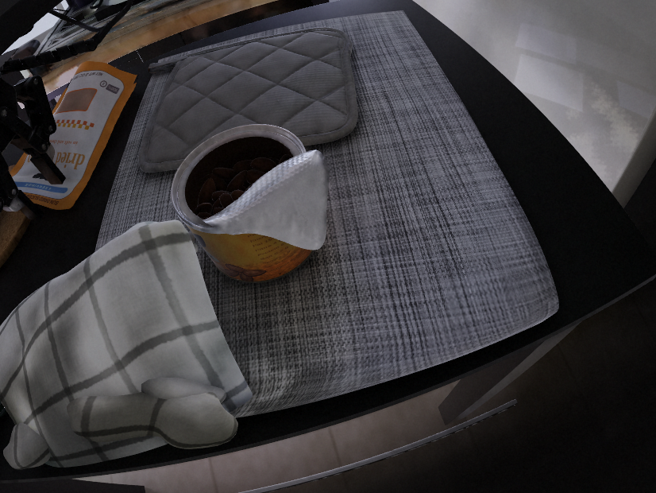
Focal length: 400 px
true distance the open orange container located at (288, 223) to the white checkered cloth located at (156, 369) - 0.101 m.
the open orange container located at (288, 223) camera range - 0.205 m.
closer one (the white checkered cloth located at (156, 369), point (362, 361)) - The white checkered cloth located at (156, 369).
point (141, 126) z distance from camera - 0.377 m.
